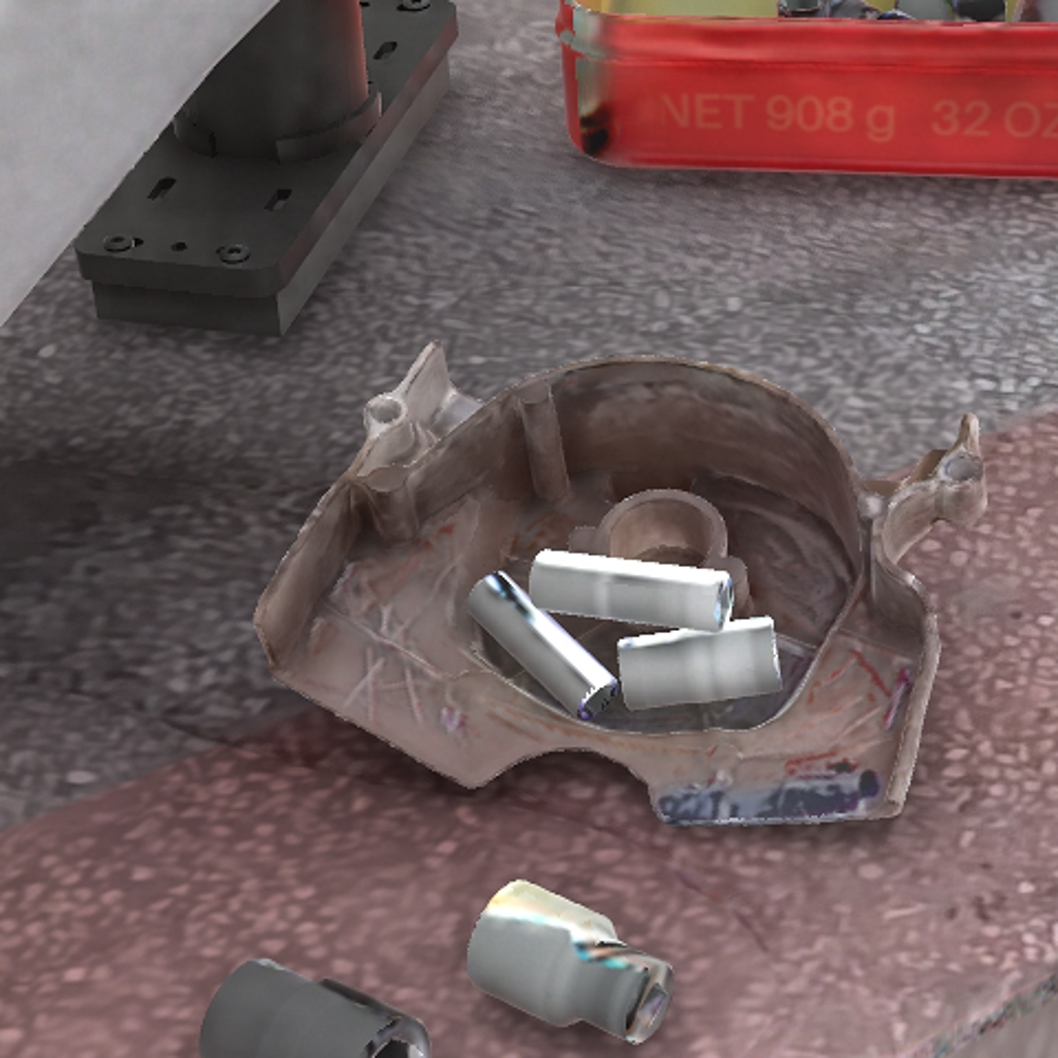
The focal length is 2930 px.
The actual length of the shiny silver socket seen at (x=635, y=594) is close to 52 millimetres.
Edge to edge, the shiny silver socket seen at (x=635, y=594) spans 15 millimetres.
